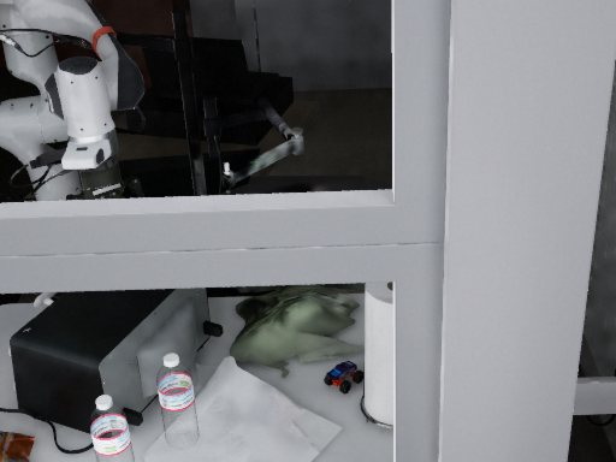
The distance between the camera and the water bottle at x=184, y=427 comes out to 5.6 ft.
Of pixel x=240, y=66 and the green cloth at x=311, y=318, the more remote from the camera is pixel x=240, y=66.
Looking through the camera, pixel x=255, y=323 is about 6.7 ft away.
